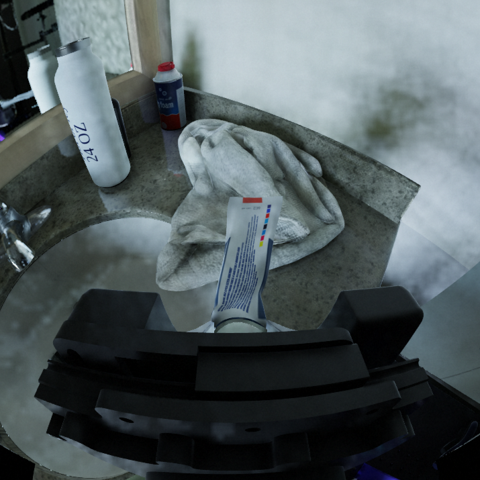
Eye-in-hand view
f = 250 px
Q1. Does the hand have to go higher or lower in its camera image to point at the white toothpaste tube @ x=247, y=303?
A1. up

Q2. Does the hand have to go higher or lower in its camera image to point at the tall white bottle @ x=100, y=148?
A2. up

Q3. To grab the tall white bottle @ x=100, y=148, do I steer left or right?
A3. left

Q4. teleop check: sideways distance from claw to the white toothpaste tube @ x=247, y=303?
A4. 0.006 meters to the right

